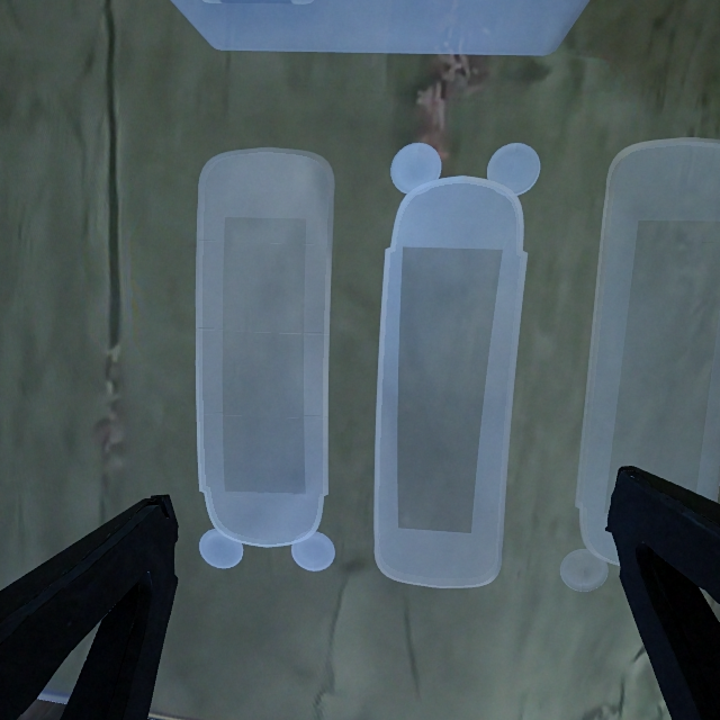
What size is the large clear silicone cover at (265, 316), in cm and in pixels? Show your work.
Physical size ≈ 19.5 cm
Endpoints: (265, 147), (265, 546)
Size in pixels = 546 − 147 = 399 px
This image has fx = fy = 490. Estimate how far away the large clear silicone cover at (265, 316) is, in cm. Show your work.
Distance = focal length × physical size ÷ size in pixels = 490 × 19.5 ÷ 399 = 23.9 cm
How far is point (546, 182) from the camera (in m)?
0.222
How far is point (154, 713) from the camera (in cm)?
28.6
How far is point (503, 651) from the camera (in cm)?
25.8
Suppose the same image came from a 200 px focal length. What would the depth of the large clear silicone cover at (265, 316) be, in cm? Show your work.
Distance = focal length × physical size ÷ size in pixels = 200 × 19.5 ÷ 399 = 9.8 cm
